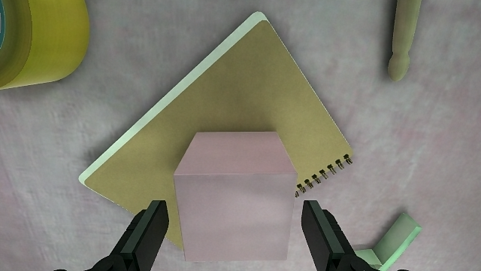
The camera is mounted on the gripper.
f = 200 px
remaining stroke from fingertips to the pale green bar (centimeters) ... 5.1
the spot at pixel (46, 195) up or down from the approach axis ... down
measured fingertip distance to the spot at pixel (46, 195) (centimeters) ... 21.4
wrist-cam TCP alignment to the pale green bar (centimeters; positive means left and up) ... (-16.9, -10.8)
